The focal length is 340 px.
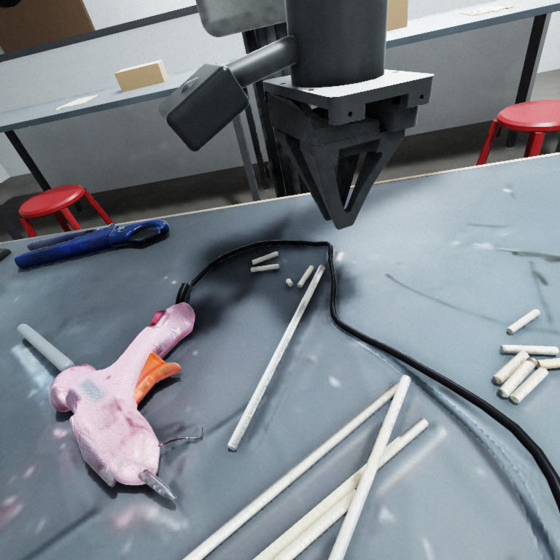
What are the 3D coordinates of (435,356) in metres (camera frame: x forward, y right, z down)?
(0.223, 0.102, 0.050)

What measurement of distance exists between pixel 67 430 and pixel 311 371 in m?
0.173

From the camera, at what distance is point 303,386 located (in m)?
0.224

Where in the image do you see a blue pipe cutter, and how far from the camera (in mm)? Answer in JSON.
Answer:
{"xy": [103, 235], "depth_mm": 414}

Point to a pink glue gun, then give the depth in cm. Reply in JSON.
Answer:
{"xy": [109, 403], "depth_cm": 21.1}

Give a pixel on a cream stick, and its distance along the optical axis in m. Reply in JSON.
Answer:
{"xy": [370, 468], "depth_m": 0.169}

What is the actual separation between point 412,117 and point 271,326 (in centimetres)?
17.4

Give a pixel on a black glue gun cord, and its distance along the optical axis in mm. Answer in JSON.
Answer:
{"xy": [554, 488], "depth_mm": 140}

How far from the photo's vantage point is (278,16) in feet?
1.514

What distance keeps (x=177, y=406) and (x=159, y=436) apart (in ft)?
0.070

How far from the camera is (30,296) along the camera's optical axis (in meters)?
0.375

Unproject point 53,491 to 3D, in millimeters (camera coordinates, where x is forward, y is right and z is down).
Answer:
(201, -135, 126)

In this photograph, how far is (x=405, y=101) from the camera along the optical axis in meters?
0.184

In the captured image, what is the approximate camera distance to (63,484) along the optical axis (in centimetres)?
20.4

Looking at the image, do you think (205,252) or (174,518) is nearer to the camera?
(174,518)

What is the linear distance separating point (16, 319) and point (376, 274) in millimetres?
360

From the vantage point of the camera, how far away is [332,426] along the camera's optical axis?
0.656 ft

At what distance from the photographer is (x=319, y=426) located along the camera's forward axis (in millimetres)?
201

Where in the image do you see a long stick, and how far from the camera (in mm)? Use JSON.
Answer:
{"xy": [261, 499], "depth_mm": 172}

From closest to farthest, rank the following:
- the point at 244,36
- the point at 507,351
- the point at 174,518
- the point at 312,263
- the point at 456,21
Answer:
the point at 174,518 < the point at 507,351 < the point at 312,263 < the point at 244,36 < the point at 456,21

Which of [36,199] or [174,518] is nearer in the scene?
[174,518]

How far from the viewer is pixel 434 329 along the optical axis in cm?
23.9
